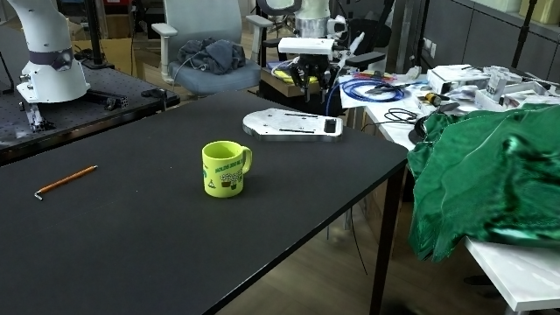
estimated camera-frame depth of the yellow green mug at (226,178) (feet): 3.1
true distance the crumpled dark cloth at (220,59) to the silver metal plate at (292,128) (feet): 4.6
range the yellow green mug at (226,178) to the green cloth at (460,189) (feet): 1.6
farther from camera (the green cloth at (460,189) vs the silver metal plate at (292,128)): silver metal plate
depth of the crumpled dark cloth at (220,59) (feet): 8.3
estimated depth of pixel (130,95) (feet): 4.8
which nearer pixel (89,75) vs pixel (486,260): pixel (486,260)
